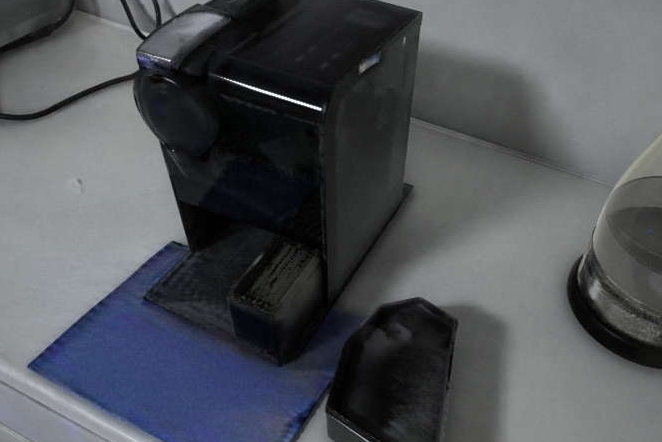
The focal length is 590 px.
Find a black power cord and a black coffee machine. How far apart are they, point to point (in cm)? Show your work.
Black power cord: pixel (33, 38), depth ~ 93.4 cm
Black coffee machine: pixel (274, 132), depth ~ 46.6 cm
Difference in the image plane ~ 53.8 cm
Depth difference = 93.4 - 46.6 = 46.8 cm
Total distance = sqrt(difference in the image plane**2 + depth difference**2) = sqrt(53.8**2 + 46.8**2) = 71.3 cm
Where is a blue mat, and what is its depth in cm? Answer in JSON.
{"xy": [133, 371], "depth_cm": 54.0}
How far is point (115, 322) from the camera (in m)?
0.576
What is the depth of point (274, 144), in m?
0.475
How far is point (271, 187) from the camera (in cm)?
51.3
